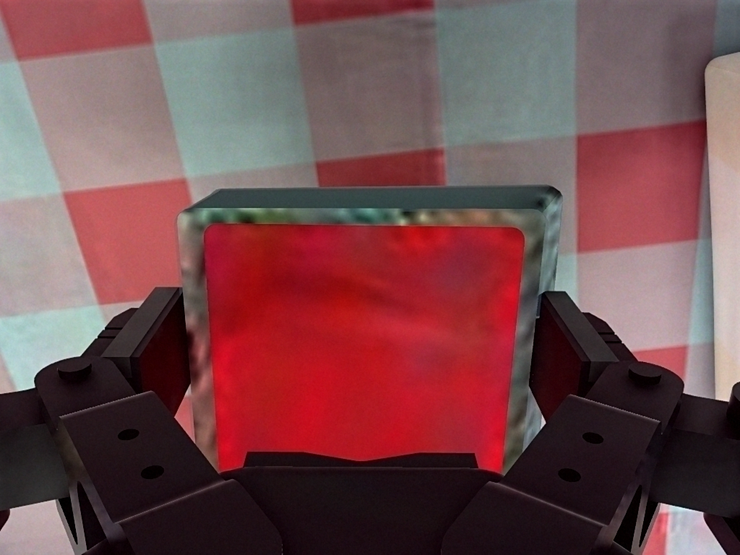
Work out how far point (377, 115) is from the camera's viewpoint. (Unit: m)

0.203 metres

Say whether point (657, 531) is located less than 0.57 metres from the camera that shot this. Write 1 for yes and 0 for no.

1

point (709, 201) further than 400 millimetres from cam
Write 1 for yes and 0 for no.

0

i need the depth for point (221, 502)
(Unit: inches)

2.6 inches

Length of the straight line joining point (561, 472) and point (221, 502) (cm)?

3.8 centimetres

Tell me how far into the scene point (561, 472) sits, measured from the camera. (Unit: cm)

7.7 centimetres

